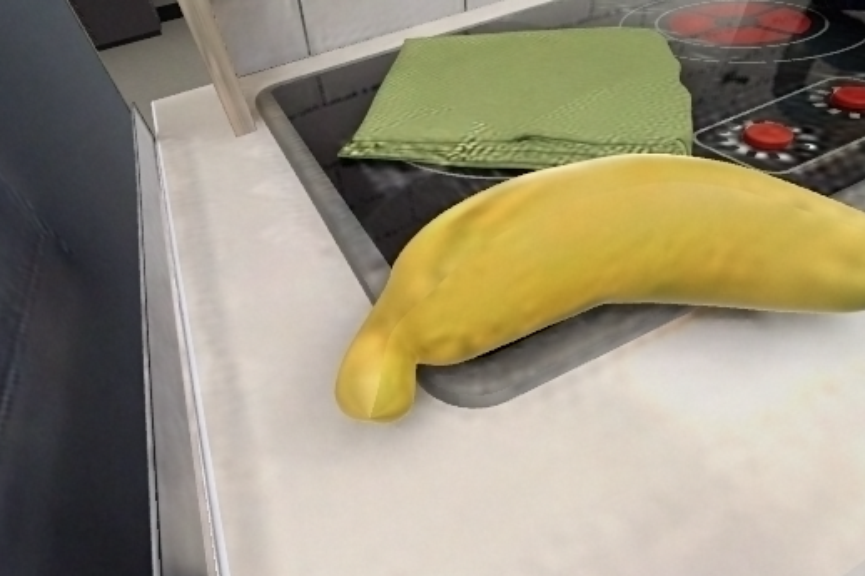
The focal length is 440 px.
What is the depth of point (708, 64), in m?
0.163
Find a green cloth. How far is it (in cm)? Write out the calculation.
Pixel: (453, 122)
Opposite edges: (371, 107), (689, 93)
Size in the image = sqrt((689 - 371)^2 + (107 - 93)^2) = 318 px
Real size: about 10.5 cm
Depth = focal length * real size / size in the image = 440 * 10.5 / 318 = 14.5 cm
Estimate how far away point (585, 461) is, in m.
0.076
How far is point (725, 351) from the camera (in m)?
0.086
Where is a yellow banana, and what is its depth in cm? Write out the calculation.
Pixel: (518, 227)
Opposite edges: (365, 319), (848, 205)
Size in the image = sqrt((848 - 365)^2 + (319 - 205)^2) = 496 px
Real size: about 8.2 cm
Depth = focal length * real size / size in the image = 440 * 8.2 / 496 = 7.3 cm
